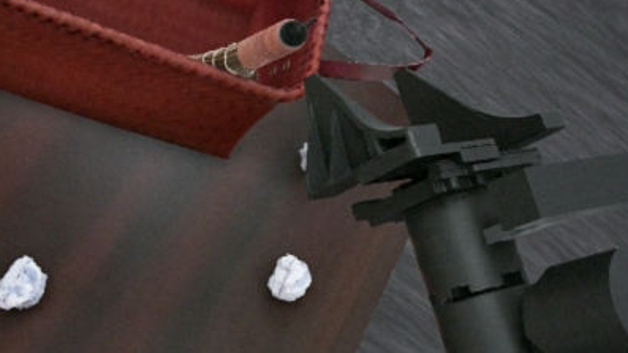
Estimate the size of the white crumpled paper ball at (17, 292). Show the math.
Actual size ≈ 4.4 cm
Opposite edges: (6, 308), (37, 266)
Apparent size = √((37 − 6)² + (308 − 266)²) = 52 px
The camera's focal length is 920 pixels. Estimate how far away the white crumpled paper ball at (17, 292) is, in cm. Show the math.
Distance from the camera = focal length × actual size / apparent size = 920 × 4.4 / 52 = 77.8 cm
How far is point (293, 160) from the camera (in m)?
1.016
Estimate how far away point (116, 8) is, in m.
1.022
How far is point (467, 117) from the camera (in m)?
0.574
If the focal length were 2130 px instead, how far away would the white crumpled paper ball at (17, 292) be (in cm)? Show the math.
Distance from the camera = focal length × actual size / apparent size = 2130 × 4.4 / 52 = 180.2 cm
